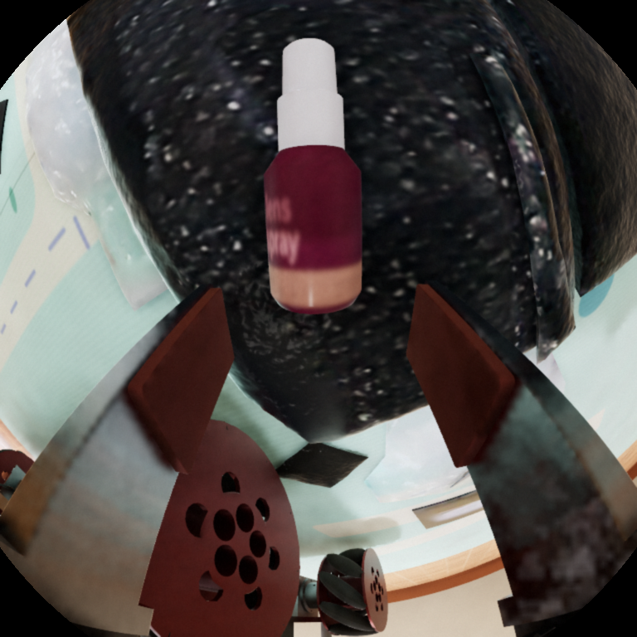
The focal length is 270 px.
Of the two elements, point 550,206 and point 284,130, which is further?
point 550,206

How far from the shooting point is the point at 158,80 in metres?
0.07

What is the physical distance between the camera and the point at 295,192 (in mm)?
65

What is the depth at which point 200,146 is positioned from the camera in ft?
0.27

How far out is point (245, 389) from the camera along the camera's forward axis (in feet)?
0.47

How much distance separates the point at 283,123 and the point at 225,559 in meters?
0.21

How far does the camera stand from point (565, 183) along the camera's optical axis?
8.6 centimetres

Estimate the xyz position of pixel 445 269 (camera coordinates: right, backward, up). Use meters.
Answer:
(0.054, -0.105, 0.021)

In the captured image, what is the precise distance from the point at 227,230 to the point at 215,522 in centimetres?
17.1

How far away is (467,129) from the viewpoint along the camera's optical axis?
0.08 meters

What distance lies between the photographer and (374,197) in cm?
9.2

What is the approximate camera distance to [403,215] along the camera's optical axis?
3.74 inches

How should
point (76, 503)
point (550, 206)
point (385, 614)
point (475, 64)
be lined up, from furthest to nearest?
point (385, 614)
point (550, 206)
point (475, 64)
point (76, 503)

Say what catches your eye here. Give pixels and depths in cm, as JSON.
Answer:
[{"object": "purple spray bottle", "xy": [307, 265], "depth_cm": 7.3}, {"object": "flat dark pouch", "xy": [313, 466], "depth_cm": 23.7}]

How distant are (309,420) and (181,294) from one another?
9.4 centimetres

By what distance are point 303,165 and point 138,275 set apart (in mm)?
141

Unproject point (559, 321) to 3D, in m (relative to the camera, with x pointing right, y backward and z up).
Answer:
(0.134, -0.108, -0.002)
